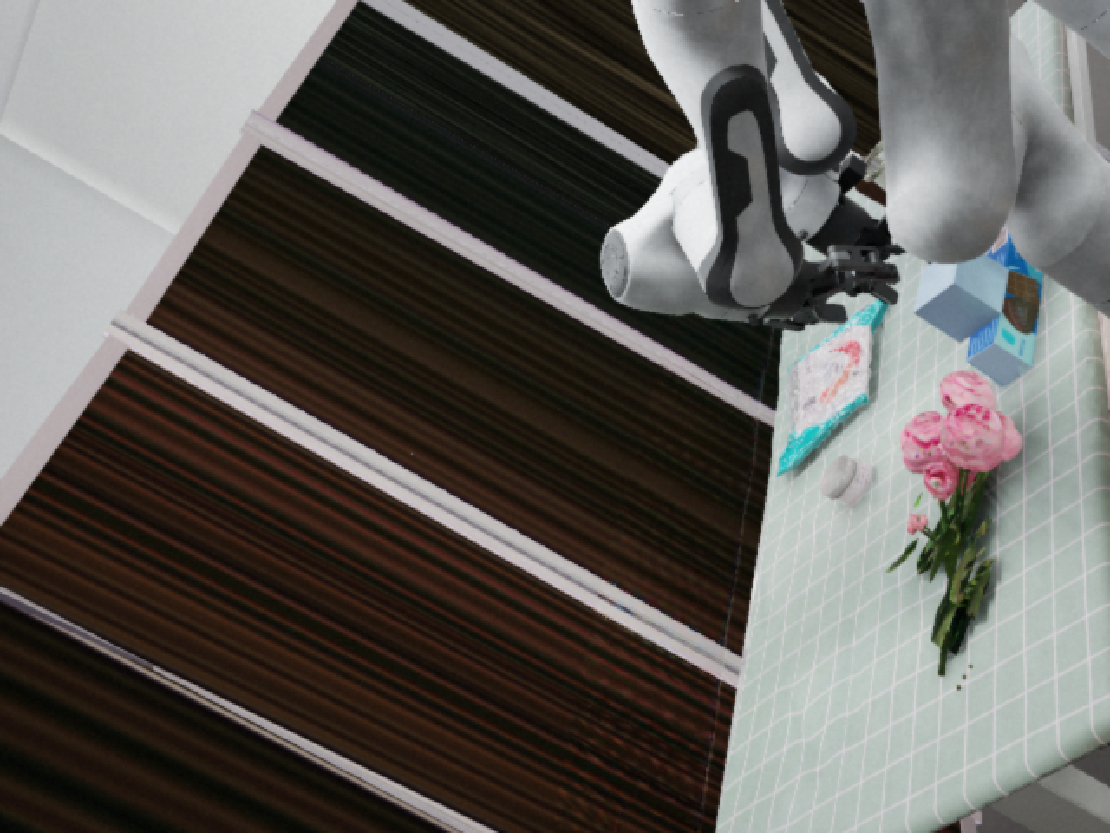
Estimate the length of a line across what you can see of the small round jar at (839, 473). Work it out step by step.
Physical span ~ 6.2 cm
Opposite edges: (827, 497), (848, 456)
Apparent span = sqrt((848 - 827)**2 + (497 - 456)**2) = 46 px
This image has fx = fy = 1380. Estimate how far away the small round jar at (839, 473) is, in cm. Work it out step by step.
Depth = focal length * physical span / apparent span = 1380 * 6.2 / 46 = 186.0 cm
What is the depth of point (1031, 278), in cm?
167.4
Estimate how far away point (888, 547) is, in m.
1.682
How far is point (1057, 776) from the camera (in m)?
1.553
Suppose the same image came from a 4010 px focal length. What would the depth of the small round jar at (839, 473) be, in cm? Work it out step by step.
Depth = focal length * physical span / apparent span = 4010 * 6.2 / 46 = 540.5 cm
